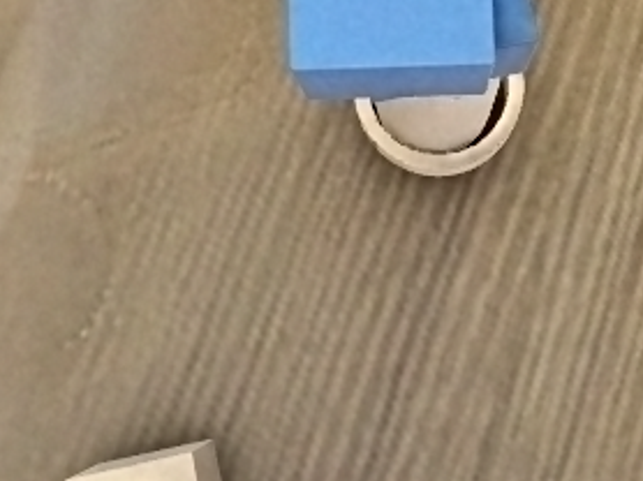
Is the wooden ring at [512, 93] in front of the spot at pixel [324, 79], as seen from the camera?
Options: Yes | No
No
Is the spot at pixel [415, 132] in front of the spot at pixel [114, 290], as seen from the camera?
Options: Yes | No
Yes
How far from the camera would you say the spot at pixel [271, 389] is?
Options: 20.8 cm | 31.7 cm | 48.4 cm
31.7 cm
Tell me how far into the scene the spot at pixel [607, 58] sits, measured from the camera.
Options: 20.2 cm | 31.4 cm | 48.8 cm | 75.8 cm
31.4 cm
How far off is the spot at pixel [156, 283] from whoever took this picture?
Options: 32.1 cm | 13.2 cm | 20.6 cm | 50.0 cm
32.1 cm
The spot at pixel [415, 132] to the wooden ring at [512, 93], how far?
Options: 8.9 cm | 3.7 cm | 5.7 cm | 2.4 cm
3.7 cm
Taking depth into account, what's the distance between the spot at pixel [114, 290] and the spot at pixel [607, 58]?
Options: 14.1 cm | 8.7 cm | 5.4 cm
14.1 cm
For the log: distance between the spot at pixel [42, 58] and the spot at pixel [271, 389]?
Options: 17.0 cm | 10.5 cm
10.5 cm
